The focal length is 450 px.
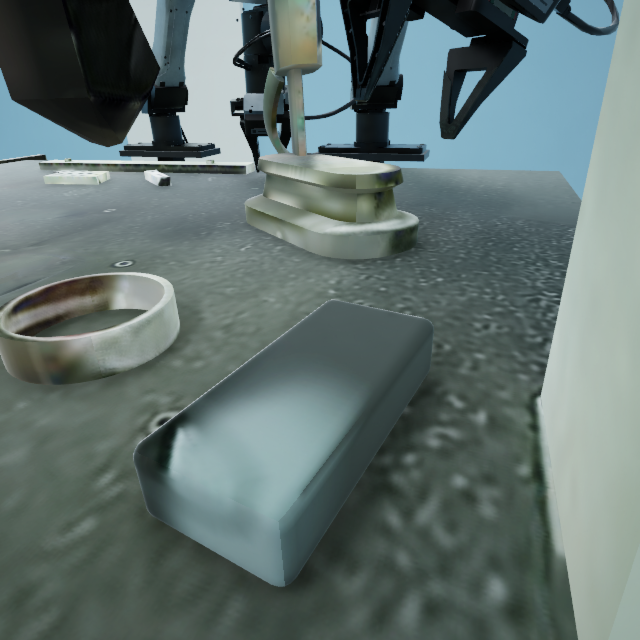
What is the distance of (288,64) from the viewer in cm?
39.2

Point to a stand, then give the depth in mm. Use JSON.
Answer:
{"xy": [292, 202], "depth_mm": 407}

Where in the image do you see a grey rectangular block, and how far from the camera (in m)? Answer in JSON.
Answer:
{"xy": [338, 387], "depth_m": 0.147}

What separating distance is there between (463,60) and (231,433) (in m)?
0.392

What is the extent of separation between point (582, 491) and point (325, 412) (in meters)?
0.069

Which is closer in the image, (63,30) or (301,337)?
(301,337)

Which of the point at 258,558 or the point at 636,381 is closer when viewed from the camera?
the point at 636,381

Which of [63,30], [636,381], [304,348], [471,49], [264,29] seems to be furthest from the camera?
[264,29]

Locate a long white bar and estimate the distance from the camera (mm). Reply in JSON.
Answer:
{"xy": [161, 167], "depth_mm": 778}

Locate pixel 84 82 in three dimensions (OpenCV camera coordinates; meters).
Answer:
(-0.154, -0.155, 0.295)

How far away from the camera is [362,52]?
13.10 inches

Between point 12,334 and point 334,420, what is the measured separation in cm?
15.8

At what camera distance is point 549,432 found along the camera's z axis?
0.522 ft

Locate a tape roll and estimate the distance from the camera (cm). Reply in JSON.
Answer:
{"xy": [112, 357], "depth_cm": 20.5}

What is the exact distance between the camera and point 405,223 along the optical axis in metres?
0.358

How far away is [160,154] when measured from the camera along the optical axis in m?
0.974

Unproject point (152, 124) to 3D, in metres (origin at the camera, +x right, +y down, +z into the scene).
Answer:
(-0.358, -0.418, 0.963)

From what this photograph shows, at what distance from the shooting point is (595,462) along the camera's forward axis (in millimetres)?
105

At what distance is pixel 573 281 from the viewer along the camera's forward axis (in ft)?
0.487

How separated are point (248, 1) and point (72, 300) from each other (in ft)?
1.735

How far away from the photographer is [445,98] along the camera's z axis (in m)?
0.395
